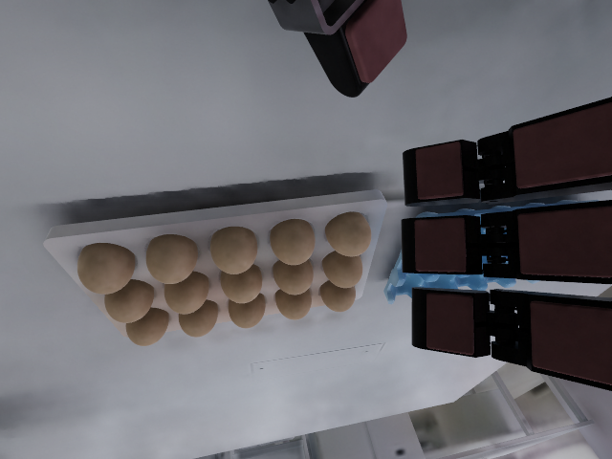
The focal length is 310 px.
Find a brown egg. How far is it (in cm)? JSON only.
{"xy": [230, 258], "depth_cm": 25.9}
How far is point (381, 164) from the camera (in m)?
0.29
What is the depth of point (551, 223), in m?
0.11
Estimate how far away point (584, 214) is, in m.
0.11
